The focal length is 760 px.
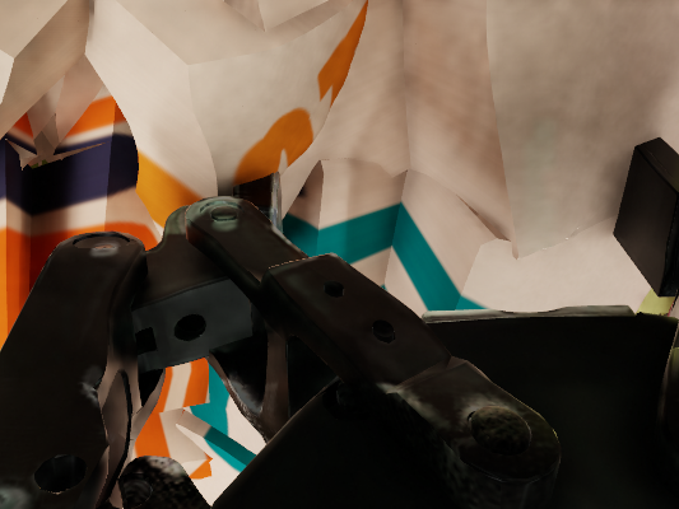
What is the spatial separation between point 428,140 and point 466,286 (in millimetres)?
34

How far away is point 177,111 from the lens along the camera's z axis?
120 mm

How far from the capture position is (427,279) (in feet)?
0.549

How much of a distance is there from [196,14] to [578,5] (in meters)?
0.059

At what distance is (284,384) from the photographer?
104 mm

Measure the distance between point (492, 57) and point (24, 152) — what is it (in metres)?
0.096

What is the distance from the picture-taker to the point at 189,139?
0.124m

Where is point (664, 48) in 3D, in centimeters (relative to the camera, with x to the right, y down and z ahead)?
(5.8, -3.6, 13.7)

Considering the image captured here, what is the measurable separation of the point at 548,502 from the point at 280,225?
0.080 m

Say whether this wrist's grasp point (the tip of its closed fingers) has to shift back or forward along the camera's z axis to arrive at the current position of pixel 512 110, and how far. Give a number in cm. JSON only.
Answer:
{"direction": "back", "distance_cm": 4.6}

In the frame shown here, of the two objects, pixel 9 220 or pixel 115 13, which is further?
pixel 9 220

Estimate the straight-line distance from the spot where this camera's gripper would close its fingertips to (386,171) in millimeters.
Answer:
11

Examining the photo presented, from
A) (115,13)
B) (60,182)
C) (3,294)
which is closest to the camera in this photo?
(115,13)

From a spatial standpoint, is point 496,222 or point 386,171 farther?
point 386,171

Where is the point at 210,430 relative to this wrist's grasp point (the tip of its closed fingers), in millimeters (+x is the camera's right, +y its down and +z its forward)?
(-54, 70, 25)

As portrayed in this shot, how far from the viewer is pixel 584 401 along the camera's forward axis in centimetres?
9.0

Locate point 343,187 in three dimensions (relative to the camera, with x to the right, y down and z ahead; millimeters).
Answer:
(1, -14, 161)

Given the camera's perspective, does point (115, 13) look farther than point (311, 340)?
Yes

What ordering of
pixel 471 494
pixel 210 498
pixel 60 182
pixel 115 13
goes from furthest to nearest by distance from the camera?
pixel 210 498 → pixel 60 182 → pixel 115 13 → pixel 471 494

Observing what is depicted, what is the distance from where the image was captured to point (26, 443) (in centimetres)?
8.1

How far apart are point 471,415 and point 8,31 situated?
0.264 feet

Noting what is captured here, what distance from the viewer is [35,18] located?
107 millimetres

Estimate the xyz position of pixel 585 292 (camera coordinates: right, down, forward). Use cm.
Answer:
(5.4, 0.8, 17.0)

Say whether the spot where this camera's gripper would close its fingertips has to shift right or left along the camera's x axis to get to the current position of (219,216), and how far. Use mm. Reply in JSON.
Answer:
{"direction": "left", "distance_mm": 39}

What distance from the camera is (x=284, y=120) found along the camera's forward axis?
0.129m

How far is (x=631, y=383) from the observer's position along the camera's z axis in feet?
0.311
